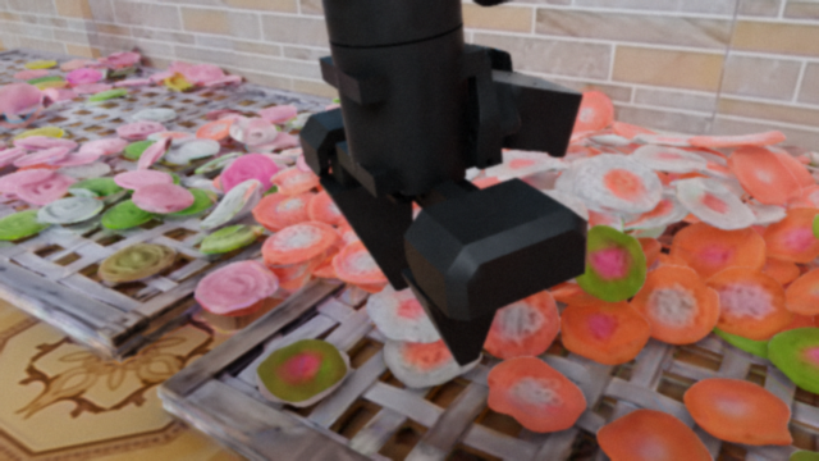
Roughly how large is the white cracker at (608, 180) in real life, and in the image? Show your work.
Physical size ≈ 6.9 cm
Endpoints: (577, 176), (661, 189)
Size in pixels = √((661 − 577)² + (189 − 176)²) = 85 px
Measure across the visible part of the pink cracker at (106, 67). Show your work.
Physical size ≈ 13.9 cm
Endpoints: (66, 76), (140, 61)
Size in pixels = √((140 − 66)² + (76 − 61)²) = 76 px
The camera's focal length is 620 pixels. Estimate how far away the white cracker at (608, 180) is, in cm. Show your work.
Depth = focal length × physical size / size in pixels = 620 × 6.9 / 85 = 50.3 cm
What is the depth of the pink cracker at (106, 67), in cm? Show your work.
Depth = focal length × physical size / size in pixels = 620 × 13.9 / 76 = 113.4 cm
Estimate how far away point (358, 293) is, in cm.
52.5
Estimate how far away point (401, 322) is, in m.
0.467
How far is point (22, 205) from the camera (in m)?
0.707
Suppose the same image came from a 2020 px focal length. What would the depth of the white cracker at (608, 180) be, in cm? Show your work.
Depth = focal length × physical size / size in pixels = 2020 × 6.9 / 85 = 164.0 cm
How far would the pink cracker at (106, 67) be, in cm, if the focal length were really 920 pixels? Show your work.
Depth = focal length × physical size / size in pixels = 920 × 13.9 / 76 = 168.3 cm
